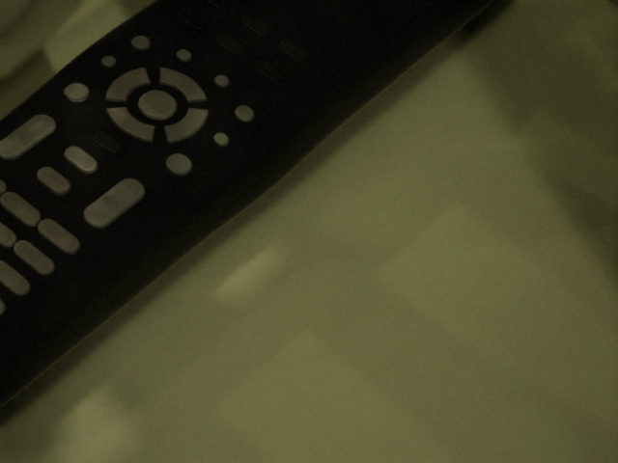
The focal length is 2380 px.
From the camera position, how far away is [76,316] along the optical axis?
570mm

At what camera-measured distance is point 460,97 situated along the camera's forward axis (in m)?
0.65

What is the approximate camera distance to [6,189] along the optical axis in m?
0.58

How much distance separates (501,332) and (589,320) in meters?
0.02

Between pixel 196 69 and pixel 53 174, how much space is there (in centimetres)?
5.1

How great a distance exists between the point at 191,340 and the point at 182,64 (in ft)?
0.24

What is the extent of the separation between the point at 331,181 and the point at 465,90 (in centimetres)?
5.2

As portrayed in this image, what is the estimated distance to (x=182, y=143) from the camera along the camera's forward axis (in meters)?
0.60

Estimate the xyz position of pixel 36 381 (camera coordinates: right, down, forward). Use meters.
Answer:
(-0.066, 0.037, 0.581)

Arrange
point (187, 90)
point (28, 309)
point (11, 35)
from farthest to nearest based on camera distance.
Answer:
point (11, 35)
point (187, 90)
point (28, 309)

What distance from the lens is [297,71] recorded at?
61.5cm

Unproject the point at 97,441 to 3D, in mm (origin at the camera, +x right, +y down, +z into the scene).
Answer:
(-51, 50, 571)

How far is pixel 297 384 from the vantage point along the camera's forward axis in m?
0.59

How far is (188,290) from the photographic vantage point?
1.976 ft

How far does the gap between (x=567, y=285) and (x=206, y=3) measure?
0.12 m

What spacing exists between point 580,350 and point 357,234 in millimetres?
65

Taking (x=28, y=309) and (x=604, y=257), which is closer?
(x=28, y=309)

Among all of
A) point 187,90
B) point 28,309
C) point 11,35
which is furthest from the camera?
point 11,35

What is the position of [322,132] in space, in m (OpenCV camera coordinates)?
(0.003, -0.026, 0.621)

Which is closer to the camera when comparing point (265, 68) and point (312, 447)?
point (312, 447)

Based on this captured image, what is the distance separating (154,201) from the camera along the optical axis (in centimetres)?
58.5

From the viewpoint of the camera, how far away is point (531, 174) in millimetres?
637

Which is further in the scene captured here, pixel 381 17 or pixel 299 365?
pixel 381 17
